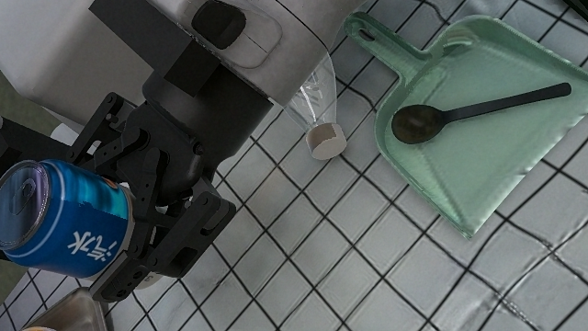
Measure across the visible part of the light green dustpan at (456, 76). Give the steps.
Real span ≈ 14.1 cm
Edges: (383, 155), (506, 23)
Apparent span = √((506 − 383)² + (155 − 23)²) = 180 px
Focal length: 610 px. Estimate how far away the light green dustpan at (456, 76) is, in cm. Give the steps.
Depth = focal length × real span / apparent span = 610 × 14.1 / 180 = 47.8 cm
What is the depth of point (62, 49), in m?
0.780
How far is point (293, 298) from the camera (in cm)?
51.6
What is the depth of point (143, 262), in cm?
37.3
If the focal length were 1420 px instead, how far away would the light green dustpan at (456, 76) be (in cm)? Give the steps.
Depth = focal length × real span / apparent span = 1420 × 14.1 / 180 = 111.2 cm
